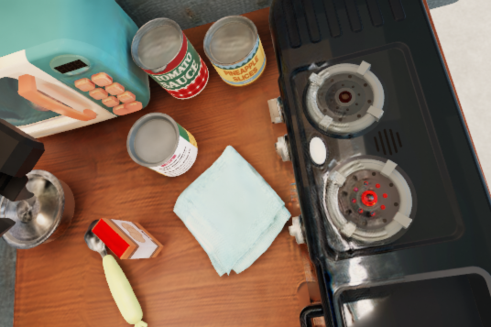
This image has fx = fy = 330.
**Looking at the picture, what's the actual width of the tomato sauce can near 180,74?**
My estimate is 61 mm.

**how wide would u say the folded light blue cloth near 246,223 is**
Looks like 122 mm.

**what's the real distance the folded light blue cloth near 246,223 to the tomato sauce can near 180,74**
Close to 193 mm.

